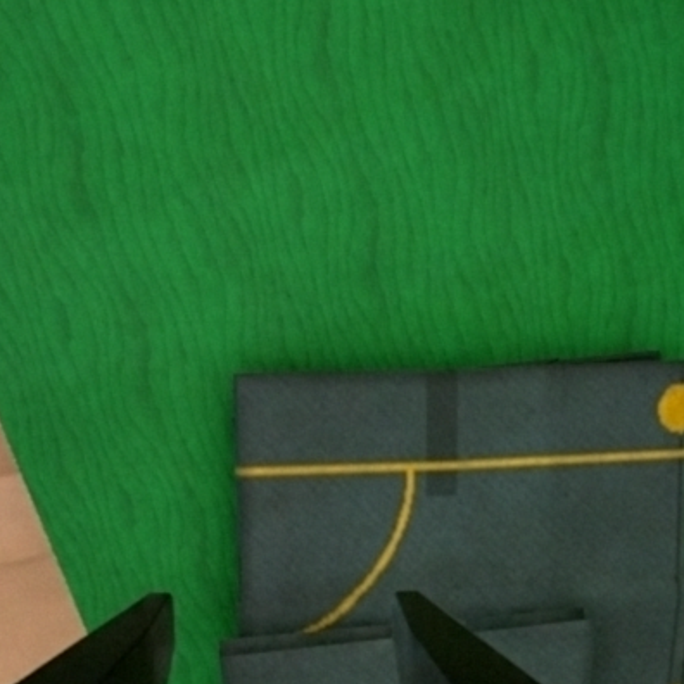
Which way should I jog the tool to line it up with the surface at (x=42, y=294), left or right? Left
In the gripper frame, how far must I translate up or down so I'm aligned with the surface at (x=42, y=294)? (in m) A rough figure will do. Up by 0.06m
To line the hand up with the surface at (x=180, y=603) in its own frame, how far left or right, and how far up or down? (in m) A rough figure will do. Left by 0.04m and down by 0.05m
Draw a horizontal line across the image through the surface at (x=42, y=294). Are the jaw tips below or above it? Below
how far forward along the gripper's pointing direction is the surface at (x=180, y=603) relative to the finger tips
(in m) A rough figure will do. 0.09m
